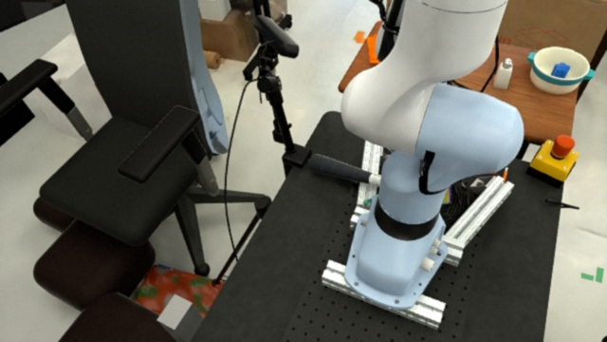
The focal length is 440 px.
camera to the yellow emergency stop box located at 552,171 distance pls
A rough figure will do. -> About 99 cm.
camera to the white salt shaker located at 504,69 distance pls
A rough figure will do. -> About 116 cm.
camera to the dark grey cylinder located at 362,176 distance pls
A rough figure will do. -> About 97 cm.
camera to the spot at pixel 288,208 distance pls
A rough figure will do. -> About 103 cm.
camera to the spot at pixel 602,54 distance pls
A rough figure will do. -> About 181 cm.
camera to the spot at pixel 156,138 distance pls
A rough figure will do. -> About 118 cm.
